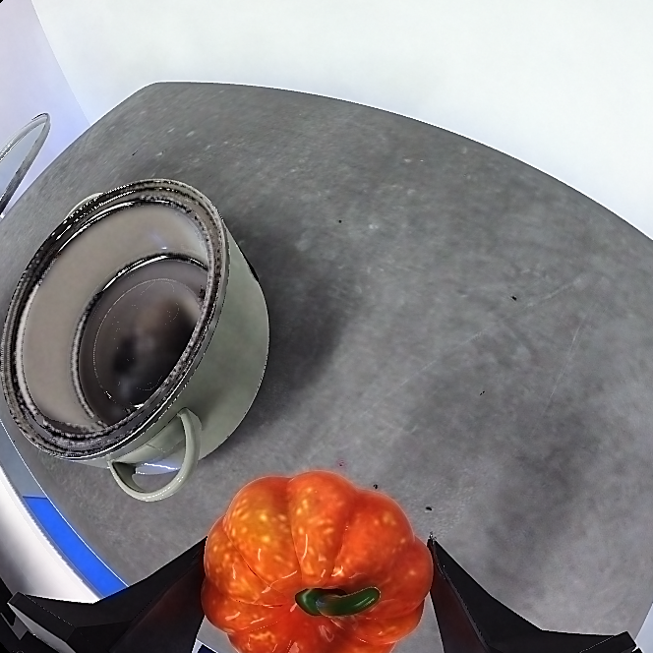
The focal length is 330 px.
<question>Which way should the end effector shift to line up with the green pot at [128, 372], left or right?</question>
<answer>left</answer>
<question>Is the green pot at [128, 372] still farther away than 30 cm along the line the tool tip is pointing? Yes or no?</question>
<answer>no</answer>
